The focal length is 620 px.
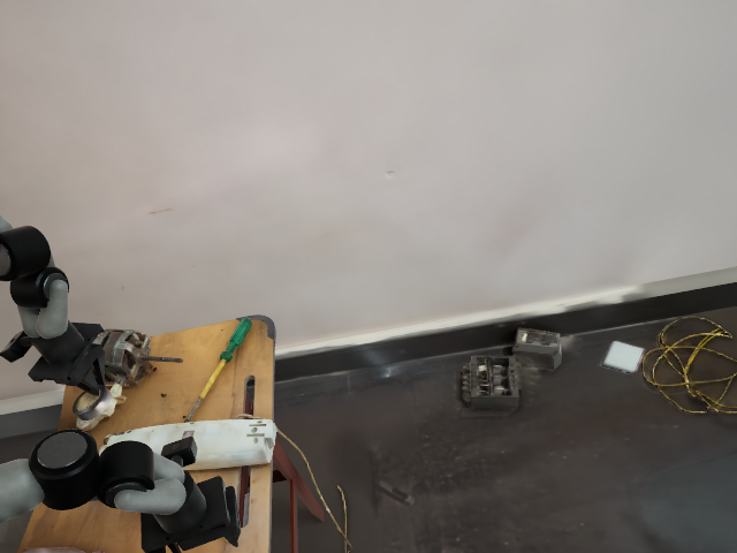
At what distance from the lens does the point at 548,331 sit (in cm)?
170.5

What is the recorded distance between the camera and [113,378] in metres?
1.105

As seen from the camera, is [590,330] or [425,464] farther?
[590,330]

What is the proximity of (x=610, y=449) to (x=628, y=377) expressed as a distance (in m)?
0.229

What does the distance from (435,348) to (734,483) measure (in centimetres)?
74.7

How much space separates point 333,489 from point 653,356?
2.917 feet

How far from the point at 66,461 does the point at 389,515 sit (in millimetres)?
926

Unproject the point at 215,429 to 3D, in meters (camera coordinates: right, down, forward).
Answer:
(-0.232, 0.232, 0.948)

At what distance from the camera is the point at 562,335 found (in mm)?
1722

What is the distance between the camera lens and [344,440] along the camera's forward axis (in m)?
1.580

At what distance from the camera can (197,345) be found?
1.179 m

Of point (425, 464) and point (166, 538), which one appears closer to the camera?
point (166, 538)

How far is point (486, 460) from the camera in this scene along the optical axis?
1.472 metres

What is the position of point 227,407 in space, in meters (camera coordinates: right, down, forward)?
(-0.237, 0.220, 1.048)

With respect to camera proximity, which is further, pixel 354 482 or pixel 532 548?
pixel 354 482

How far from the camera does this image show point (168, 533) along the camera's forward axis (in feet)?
2.390

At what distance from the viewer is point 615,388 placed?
156.6 cm

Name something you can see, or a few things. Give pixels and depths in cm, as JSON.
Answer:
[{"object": "dark grey open box", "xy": [503, 376], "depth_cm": 160.6}, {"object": "grey rectangular box", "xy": [547, 348], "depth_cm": 161.0}, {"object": "green handled screwdriver", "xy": [236, 343], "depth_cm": 114.1}, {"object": "white square", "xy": [616, 358], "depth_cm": 163.2}, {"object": "black insulation tape roll", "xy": [99, 406], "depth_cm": 93.5}]
